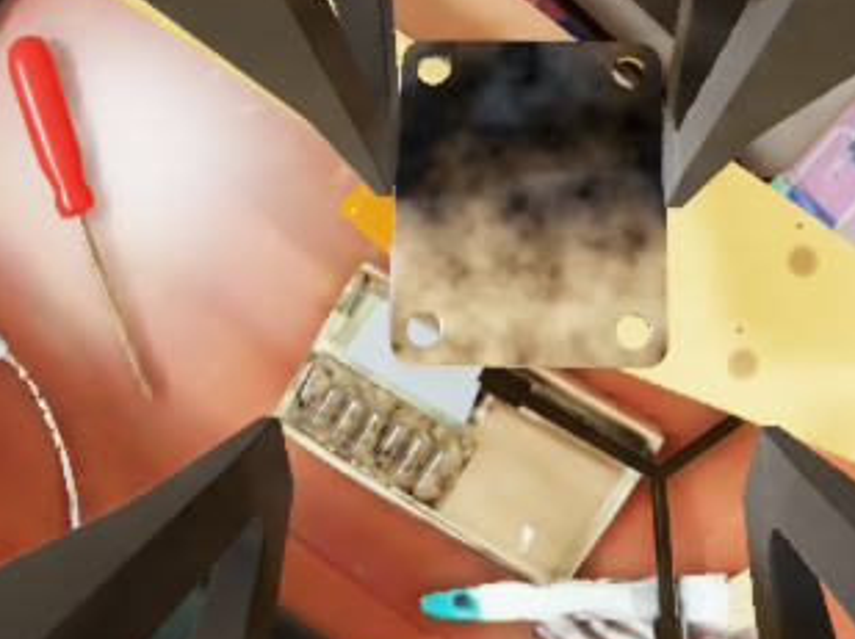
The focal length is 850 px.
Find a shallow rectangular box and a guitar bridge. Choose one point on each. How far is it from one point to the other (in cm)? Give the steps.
Shallow rectangular box: pixel (535, 524), depth ~ 38.4 cm
Guitar bridge: pixel (372, 430), depth ~ 37.0 cm
Offset across the image ~ 8.6 cm
Depth offset = 38.4 - 37.0 = 1.4 cm
Distance = sqrt(offset across the image**2 + depth offset**2) = sqrt(8.6**2 + 1.4**2) = 8.7 cm
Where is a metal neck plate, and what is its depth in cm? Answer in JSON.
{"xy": [576, 244], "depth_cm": 15.5}
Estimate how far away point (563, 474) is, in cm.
38.1
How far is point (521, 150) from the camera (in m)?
0.158
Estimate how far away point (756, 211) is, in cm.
24.0
